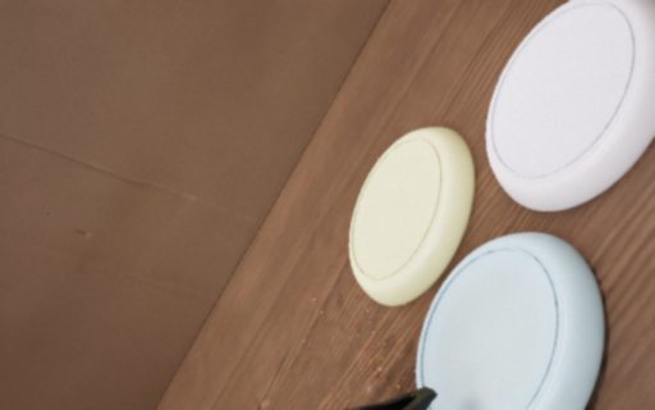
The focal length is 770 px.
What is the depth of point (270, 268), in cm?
101.0
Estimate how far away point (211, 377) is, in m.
1.06
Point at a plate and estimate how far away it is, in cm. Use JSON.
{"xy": [385, 245], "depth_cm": 73.7}
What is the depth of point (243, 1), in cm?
92.0
